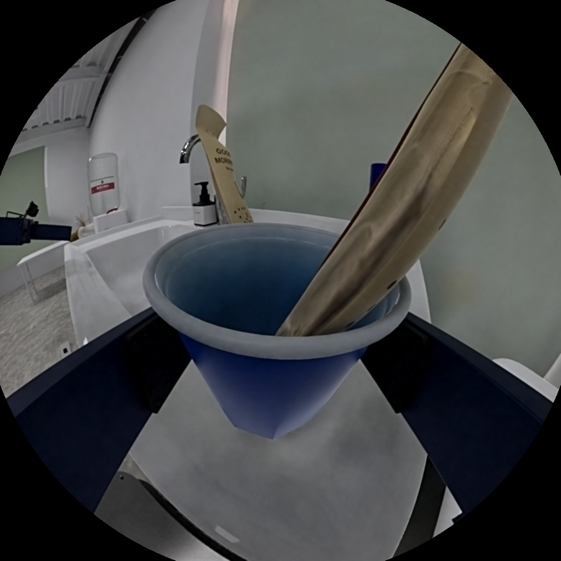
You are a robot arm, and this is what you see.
Along the approach direction, how far must the gripper still advance to reach the spot at 223,121?
About 4.0 inches, forward only.
What is the forward (approach-axis) distance from the jaw tips to the spot at 244,209?
Approx. 3.7 inches.
What would it take, sideways and vertically, for the arm to point at the spot at 223,121?
It needs 2.1 inches to the left and 6.2 inches up.
If the end effector wanted to touch the spot at 251,269, how should it shift along each of its own axes?
I'd say 0.4 inches to the left, 0.8 inches up and 0.3 inches forward.
